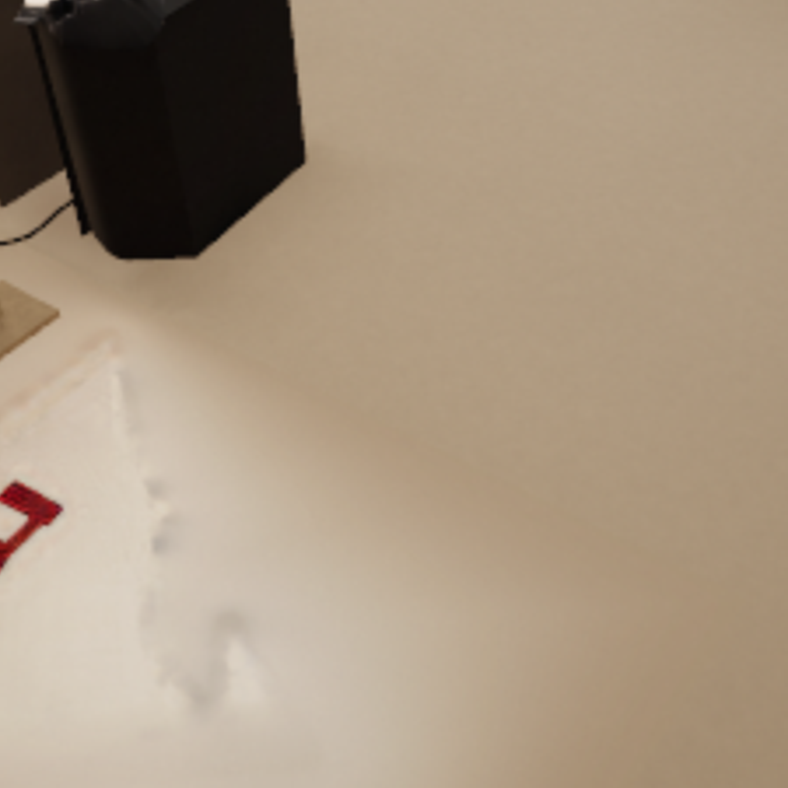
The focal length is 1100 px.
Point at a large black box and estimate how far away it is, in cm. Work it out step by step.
Position in the image: (218, 54)
Opposite edges: (52, 123), (296, 60)
Apparent size = sqrt((296 - 52)^2 + (123 - 60)^2) = 252 px
Physical size ≈ 53.1 cm
Distance from the camera = focal length * physical size / apparent size = 1100 * 53.1 / 252 = 231.8 cm
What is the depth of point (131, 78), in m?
2.024
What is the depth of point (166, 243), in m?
2.274
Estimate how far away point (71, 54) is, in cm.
200.1
